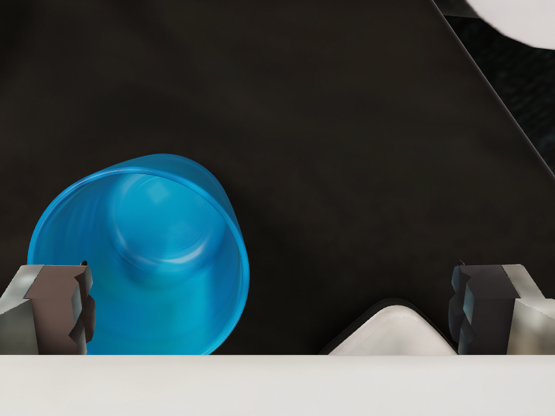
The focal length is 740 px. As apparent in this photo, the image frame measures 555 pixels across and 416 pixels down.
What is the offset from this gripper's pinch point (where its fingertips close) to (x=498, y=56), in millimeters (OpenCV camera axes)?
(260, -197, 702)

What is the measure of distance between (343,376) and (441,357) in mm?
17

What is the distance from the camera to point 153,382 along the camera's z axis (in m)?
0.110

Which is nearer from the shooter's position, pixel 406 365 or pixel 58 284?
pixel 406 365

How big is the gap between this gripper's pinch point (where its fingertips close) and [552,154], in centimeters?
81.0

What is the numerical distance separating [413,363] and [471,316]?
0.042 m

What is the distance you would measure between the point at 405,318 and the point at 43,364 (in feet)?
0.759

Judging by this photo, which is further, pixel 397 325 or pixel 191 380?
pixel 397 325

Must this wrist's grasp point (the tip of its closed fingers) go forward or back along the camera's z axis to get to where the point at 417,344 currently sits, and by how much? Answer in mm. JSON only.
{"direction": "forward", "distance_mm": 156}

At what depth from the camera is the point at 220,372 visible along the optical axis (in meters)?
0.112

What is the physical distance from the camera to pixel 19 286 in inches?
6.03

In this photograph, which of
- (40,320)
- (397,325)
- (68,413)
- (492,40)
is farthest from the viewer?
(492,40)

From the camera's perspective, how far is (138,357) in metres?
0.116

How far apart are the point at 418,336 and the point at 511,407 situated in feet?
0.732

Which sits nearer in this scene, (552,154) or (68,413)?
(68,413)

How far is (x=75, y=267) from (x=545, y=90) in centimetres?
82.1

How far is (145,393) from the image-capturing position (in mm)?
107

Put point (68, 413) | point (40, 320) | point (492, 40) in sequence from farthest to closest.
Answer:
point (492, 40), point (40, 320), point (68, 413)

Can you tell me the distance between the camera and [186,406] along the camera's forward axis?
0.105 m

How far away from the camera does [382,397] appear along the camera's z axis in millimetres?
107

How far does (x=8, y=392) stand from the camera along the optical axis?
107 millimetres

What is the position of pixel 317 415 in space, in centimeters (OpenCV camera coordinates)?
(0.6, 2.9, 10.3)

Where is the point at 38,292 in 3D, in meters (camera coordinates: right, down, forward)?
(-0.049, 0.017, 0.151)

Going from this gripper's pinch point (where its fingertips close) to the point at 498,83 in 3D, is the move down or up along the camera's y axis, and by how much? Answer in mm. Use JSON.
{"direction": "up", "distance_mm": 167}

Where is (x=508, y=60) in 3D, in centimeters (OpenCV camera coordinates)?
(27.1, -17.4, 87.3)

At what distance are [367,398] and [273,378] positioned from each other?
0.047 feet

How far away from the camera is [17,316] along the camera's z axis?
0.480ft
